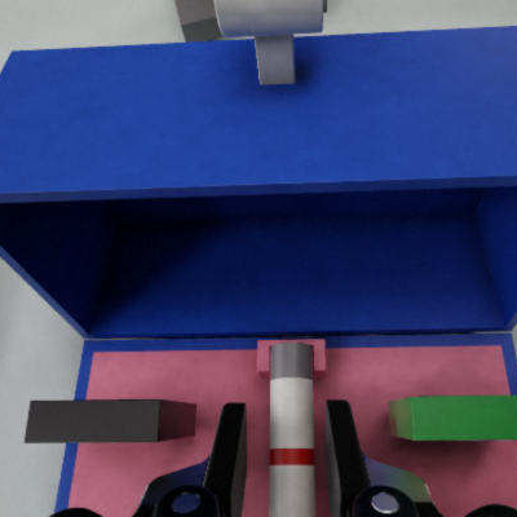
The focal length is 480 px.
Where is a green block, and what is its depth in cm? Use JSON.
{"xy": [458, 409], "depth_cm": 10.3}
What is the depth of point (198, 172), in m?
0.096
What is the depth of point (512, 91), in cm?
10.3
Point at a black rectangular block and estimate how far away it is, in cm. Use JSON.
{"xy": [60, 427], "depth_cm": 10.6}
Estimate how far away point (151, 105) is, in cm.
10.8
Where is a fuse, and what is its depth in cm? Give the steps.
Location: (286, 474)
Opposite edges: (270, 429), (314, 429)
Size in the image = 314 - 270 = 44 px
True size: about 1.2 cm
Distance from the camera = focal length * true size / size in the image = 480 * 1.2 / 44 = 13.1 cm
